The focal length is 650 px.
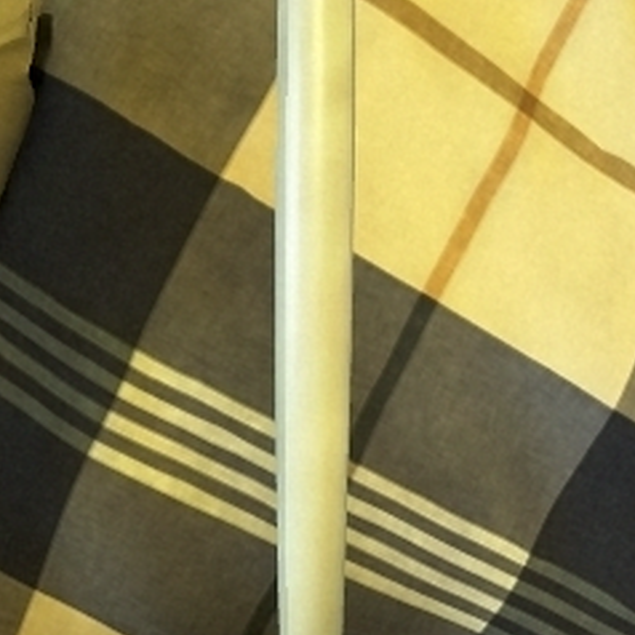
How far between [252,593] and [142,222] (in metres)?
0.13

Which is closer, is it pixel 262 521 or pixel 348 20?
pixel 348 20

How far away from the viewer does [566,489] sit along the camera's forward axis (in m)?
0.22

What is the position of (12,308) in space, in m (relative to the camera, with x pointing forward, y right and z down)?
(0.200, -0.102, -0.004)

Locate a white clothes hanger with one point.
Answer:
(302, 425)

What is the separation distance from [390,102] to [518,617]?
0.19 meters

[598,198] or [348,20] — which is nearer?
[348,20]

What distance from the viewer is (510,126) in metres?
0.21

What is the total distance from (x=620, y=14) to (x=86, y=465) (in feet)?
0.82

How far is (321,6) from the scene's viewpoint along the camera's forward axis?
53 millimetres

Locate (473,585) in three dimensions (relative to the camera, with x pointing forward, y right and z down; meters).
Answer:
(0.216, 0.057, 0.096)

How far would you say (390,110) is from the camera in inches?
7.91

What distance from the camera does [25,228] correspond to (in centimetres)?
19.5

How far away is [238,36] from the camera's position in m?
0.19

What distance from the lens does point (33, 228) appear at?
0.19 m

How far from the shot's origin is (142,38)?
0.618ft

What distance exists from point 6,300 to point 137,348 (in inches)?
1.97
